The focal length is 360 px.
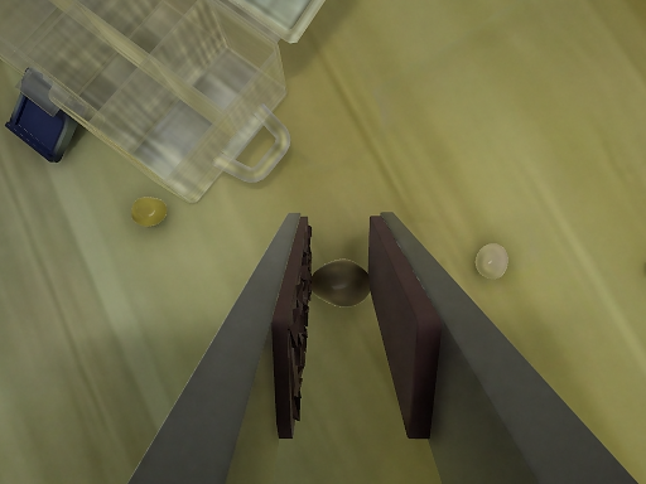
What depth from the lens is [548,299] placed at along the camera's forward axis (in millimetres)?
138

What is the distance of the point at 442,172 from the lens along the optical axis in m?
0.145

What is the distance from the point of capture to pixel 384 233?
3.15 inches

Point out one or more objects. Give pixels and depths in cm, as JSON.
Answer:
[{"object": "small pale gemstone", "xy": [491, 265], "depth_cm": 13.4}, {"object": "small brown gemstone", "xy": [352, 281], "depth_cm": 9.5}, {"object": "small yellow gemstone", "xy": [153, 207], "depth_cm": 13.8}]

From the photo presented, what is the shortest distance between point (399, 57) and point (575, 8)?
7.9 cm

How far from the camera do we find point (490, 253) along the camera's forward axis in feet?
0.442

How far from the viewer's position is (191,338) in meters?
0.137

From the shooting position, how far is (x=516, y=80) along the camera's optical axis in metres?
0.150

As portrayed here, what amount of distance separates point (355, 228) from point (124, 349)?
9.9cm

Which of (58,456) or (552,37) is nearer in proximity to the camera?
(58,456)

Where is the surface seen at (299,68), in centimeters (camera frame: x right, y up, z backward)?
(-1.0, 7.3, -15.2)

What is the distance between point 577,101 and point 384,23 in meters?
0.086

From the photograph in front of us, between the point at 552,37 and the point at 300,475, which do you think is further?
the point at 552,37

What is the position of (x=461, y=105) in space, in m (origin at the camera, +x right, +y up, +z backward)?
(0.057, 0.056, -0.149)

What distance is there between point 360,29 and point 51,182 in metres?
0.142

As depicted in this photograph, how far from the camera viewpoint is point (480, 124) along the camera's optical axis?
0.148 metres

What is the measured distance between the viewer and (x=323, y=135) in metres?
0.148
